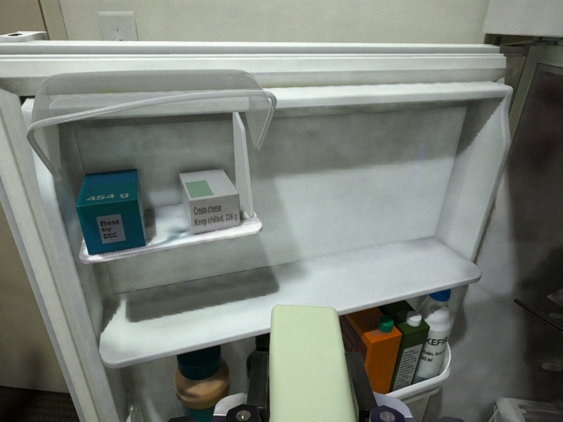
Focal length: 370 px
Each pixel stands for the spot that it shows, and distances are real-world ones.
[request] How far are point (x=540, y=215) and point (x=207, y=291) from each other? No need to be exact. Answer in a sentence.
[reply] That's roughly 63 cm.
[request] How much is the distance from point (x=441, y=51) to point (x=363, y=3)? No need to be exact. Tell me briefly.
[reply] ~22 cm
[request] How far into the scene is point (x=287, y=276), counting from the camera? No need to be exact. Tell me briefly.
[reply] 61 cm or so.
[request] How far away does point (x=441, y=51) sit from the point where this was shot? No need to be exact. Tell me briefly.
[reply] Depth: 54 cm.
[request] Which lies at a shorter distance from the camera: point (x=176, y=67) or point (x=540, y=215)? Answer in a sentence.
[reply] The nearer one is point (x=176, y=67).
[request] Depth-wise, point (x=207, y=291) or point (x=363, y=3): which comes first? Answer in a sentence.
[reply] It looks like point (x=207, y=291) is nearer.
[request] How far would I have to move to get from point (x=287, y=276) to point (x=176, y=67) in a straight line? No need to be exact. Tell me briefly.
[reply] About 35 cm, straight-line.
